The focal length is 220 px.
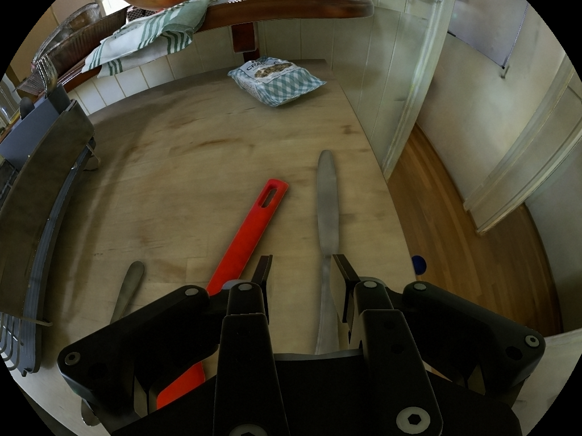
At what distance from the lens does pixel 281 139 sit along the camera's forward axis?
25.7 centimetres

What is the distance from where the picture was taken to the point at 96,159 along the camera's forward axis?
274 mm

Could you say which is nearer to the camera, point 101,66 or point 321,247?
point 321,247

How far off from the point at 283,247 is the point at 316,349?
0.090 metres

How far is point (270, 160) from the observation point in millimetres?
240

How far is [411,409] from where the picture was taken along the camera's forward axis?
0.073 feet

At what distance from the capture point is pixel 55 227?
168mm

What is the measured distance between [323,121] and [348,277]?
240mm

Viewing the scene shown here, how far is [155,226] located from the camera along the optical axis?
0.667ft

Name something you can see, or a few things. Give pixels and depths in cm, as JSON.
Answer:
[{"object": "red spatula", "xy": [233, 254], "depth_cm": 17.6}, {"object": "snack packet", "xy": [268, 84], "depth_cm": 25.8}, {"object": "silver utensil", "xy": [120, 307], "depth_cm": 15.2}, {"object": "green striped white towel", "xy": [137, 36], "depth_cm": 19.3}, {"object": "table knife", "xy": [327, 182], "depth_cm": 21.8}]

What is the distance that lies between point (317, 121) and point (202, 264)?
8.84 inches

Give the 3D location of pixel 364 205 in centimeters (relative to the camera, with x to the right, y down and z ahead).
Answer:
(7.2, -1.2, 20.7)

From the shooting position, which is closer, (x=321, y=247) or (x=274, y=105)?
(x=321, y=247)

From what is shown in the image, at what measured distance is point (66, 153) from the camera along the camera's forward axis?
17.2 cm

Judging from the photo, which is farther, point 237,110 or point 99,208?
point 237,110

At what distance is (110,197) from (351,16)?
44.5cm

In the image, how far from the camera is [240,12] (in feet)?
0.690

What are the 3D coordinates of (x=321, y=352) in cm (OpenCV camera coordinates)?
(2.2, 9.8, 14.0)
